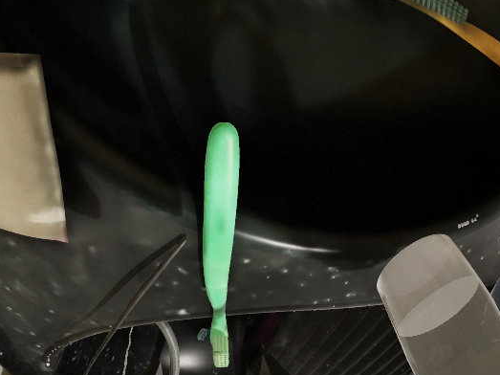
forward gap from the gripper tips along the approach axis to the grey hose at pixel <169, 338> (centimeters) = 29.9
forward gap from the gripper tips along the approach axis to the green brush at pixel <222, 142> (centimeters) = 3.5
forward gap from the gripper tips along the approach axis to the surface at <355, 9> (centimeters) = 19.0
forward gap from the gripper tips along the approach axis to the surface at <25, 42> (centimeters) = 4.6
lateral correction for the grey hose at pixel <169, 338> = left
required lateral move for the surface at <355, 9> = right
shift to point the jaws at the green brush at pixel <222, 142> (centimeters; positive means left and down) = (-0.4, -7.8)
